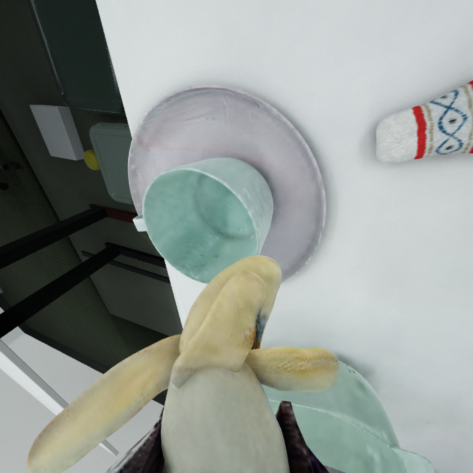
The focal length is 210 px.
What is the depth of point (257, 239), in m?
0.176
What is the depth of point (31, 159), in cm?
132.3
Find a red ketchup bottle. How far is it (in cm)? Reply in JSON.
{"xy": [449, 129], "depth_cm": 13.7}
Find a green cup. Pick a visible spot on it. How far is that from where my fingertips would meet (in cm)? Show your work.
Where the fingertips would meet: at (226, 411), depth ≈ 9.2 cm
Green cup: at (218, 202), depth ≈ 27.0 cm
Forward = object depth − fingertip depth = 27.0 − 9.2 = 17.8 cm
Right of the fingertips ≈ -1.8 cm
Down from the fingertips ≈ -12.2 cm
Distance = √(forward² + right² + down²) = √(17.8² + (-1.8)² + (-12.2)²) = 21.7 cm
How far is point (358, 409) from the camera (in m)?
0.256
